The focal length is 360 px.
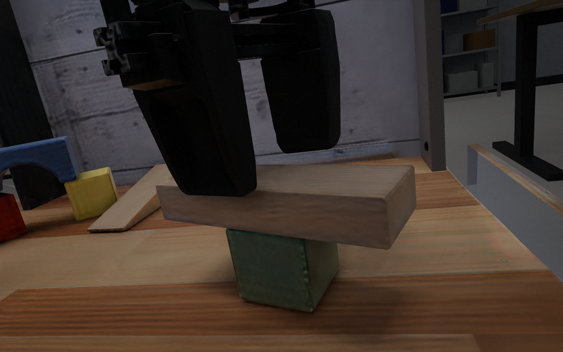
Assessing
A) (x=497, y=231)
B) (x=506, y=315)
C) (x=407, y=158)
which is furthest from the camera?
(x=407, y=158)

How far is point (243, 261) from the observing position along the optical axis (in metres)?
0.127

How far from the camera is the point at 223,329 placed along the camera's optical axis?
12.1 cm

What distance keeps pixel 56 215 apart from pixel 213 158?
23.7cm

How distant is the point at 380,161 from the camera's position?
28.4cm

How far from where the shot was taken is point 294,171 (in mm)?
126

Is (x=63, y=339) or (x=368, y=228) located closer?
(x=368, y=228)

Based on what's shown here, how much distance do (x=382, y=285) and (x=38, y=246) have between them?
0.208 m

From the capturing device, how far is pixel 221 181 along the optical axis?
0.105 metres

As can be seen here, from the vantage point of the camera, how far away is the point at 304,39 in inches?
5.21

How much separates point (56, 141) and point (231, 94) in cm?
20.4

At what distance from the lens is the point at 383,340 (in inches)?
4.12

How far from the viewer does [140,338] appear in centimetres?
12.3

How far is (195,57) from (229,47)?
1.0 cm

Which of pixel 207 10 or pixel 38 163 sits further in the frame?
pixel 38 163

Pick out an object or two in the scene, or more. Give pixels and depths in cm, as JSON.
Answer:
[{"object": "blue arch block", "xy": [55, 158], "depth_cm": 24.3}, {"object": "wooden plank", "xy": [285, 201], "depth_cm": 10.7}, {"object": "yellow cube", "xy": [86, 199], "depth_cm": 25.6}]

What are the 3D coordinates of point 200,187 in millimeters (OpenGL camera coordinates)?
(-24, -4, -109)

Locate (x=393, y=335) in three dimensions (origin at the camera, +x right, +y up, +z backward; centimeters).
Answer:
(3.3, -4.7, -10.6)
